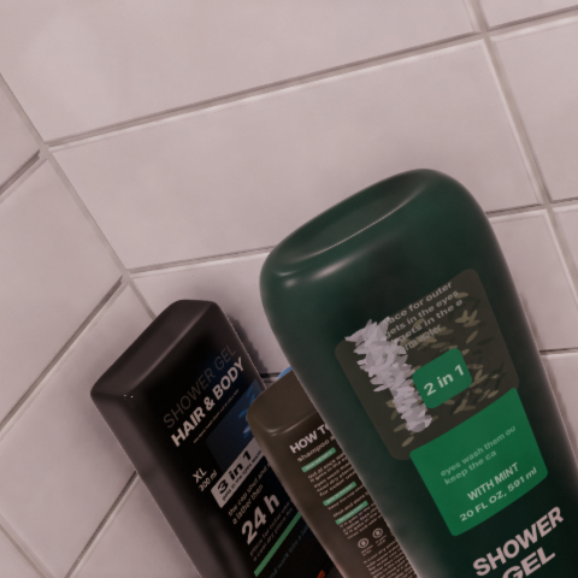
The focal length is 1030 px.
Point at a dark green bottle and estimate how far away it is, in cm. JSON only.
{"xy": [390, 322], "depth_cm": 34.5}
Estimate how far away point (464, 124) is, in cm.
38.9
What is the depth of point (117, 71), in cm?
43.0
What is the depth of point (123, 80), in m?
0.43
